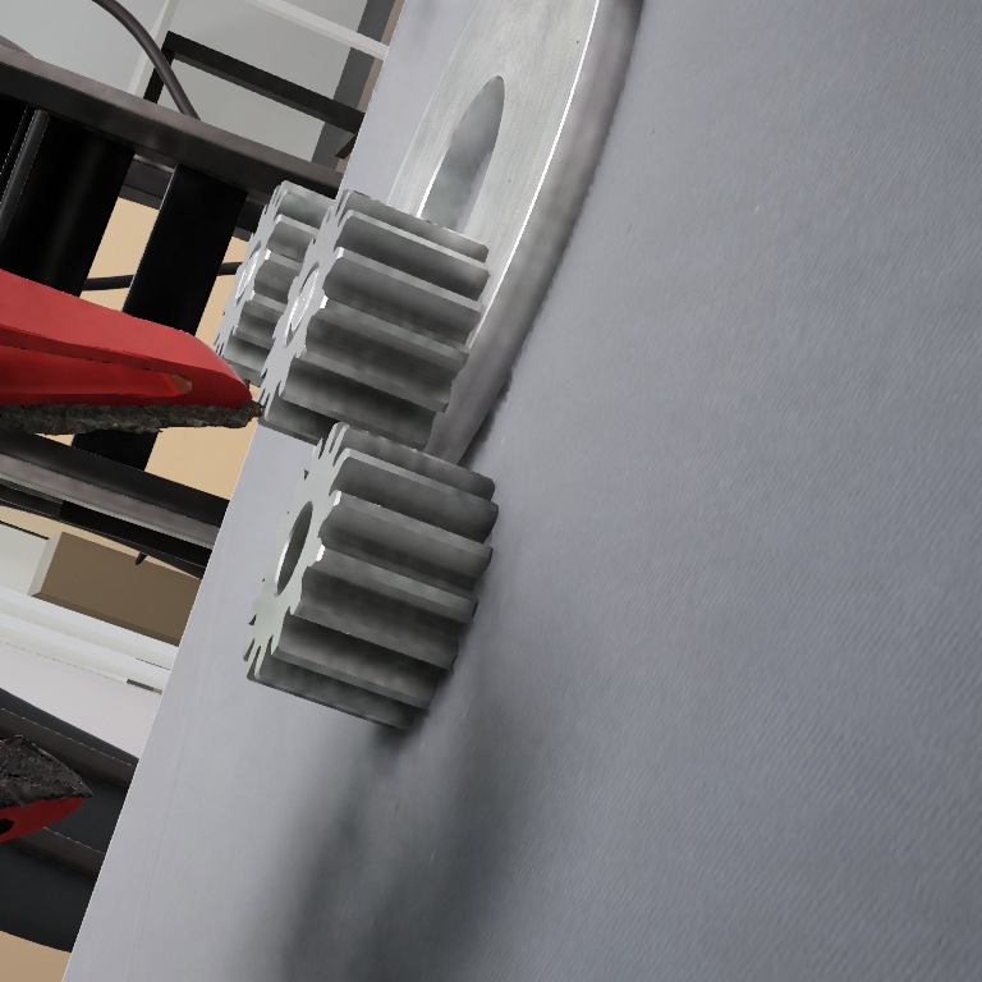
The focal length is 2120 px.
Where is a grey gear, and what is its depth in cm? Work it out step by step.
Location: (356, 583)
Edges: (327, 707), (418, 451)
Span in the image = sqrt((418 - 327)^2 + (707 - 451)^2) = 272 px
Actual span ≈ 4.1 cm
Distance = focal length * actual span / span in the image = 2120 * 4.1 / 272 = 32.0 cm
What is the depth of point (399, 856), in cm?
30.6
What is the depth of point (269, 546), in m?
0.502
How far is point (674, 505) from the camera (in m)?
0.250
